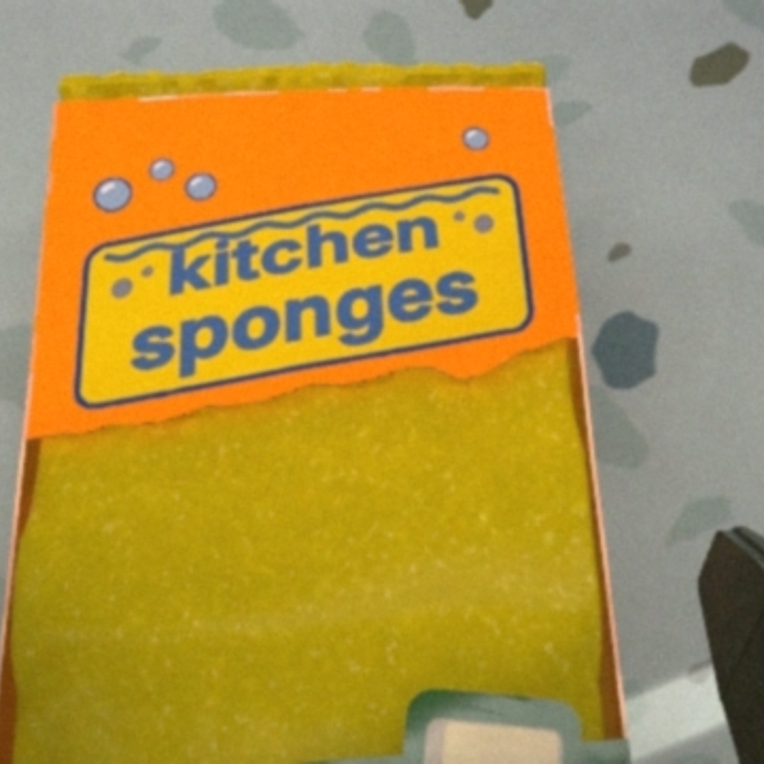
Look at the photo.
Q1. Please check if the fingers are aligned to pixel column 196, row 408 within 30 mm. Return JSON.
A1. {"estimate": true}

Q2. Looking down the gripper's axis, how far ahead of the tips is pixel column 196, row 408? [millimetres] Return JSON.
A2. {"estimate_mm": 22}

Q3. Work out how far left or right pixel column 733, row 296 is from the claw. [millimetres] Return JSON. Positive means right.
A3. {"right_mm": 76}

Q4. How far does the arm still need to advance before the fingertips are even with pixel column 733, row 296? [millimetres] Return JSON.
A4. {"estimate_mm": 89}

